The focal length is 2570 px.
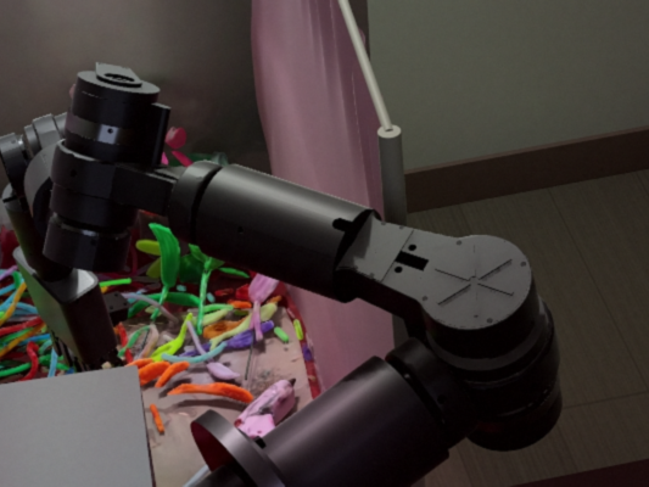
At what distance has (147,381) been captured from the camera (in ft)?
8.832

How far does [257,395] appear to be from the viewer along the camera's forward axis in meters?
2.669

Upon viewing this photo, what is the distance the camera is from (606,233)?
13.440ft

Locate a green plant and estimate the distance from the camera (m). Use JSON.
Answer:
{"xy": [194, 268], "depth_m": 2.805}

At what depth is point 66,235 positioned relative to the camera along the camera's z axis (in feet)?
6.536

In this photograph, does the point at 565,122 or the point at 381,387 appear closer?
the point at 381,387

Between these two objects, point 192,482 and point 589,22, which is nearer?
point 192,482

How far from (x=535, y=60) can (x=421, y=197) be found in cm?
29.4

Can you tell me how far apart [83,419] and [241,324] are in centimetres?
93.8

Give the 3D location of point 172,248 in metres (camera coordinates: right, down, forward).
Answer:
(-0.163, 0.006, 2.758)

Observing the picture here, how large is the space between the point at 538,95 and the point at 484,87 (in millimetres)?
96

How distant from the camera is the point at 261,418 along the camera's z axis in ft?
8.529

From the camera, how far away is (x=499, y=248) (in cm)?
185.9

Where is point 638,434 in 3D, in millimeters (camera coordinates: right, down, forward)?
(452, 274, 3702)

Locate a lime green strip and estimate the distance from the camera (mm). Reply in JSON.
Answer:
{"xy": [175, 343], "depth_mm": 2734}

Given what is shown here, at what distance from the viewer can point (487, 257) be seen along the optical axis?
6.092ft

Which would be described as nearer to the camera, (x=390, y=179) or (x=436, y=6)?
(x=390, y=179)

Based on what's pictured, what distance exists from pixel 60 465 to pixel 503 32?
2.351 m

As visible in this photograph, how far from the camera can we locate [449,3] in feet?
13.052
